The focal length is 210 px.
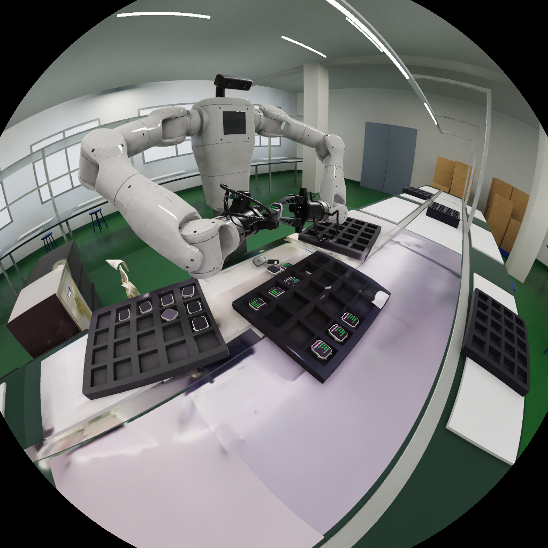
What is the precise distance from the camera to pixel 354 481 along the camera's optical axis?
0.22 meters

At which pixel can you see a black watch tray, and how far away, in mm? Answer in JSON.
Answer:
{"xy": [313, 310], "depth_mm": 560}

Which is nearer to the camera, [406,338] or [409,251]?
[406,338]

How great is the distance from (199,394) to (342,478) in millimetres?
333

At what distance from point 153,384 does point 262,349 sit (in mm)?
276

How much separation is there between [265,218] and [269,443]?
1.465 feet

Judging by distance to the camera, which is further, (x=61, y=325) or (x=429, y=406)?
(x=61, y=325)

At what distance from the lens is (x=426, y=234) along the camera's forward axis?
1.08 m

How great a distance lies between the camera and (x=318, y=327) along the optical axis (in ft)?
1.69

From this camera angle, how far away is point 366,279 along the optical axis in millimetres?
648

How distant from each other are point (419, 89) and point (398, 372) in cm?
218.9

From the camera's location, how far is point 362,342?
49.0 centimetres

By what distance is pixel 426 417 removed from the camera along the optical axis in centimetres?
29.6

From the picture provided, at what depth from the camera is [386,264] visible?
788mm

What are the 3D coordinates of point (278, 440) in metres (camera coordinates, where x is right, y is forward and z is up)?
(0.008, 0.306, -0.309)

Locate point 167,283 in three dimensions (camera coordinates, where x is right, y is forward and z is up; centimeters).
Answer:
(-104.9, 190.3, -9.8)

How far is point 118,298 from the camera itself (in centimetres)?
169.8
